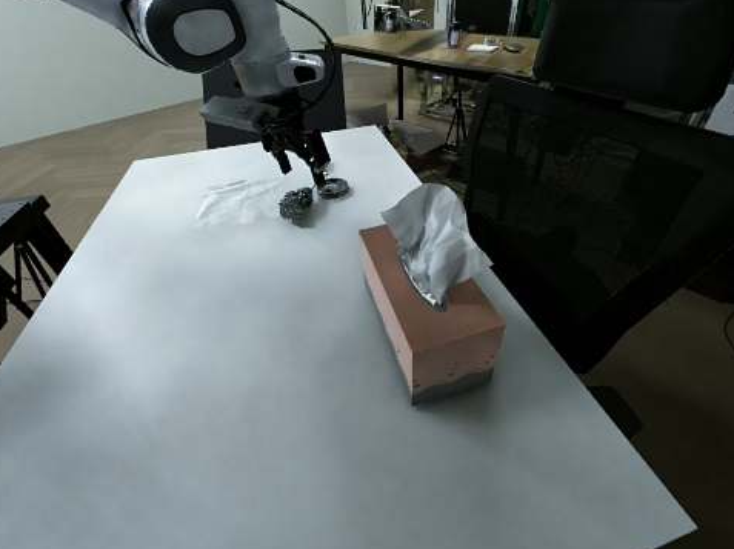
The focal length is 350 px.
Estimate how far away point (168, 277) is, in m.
0.661
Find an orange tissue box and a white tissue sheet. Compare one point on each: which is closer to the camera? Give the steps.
Orange tissue box: at (448, 363), depth ≈ 40.9 cm
White tissue sheet: at (245, 212), depth ≈ 82.8 cm
Compare the depths: 40.9 < 82.8
Closer to the camera: orange tissue box
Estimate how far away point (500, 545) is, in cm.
33.6
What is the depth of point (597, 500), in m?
0.360
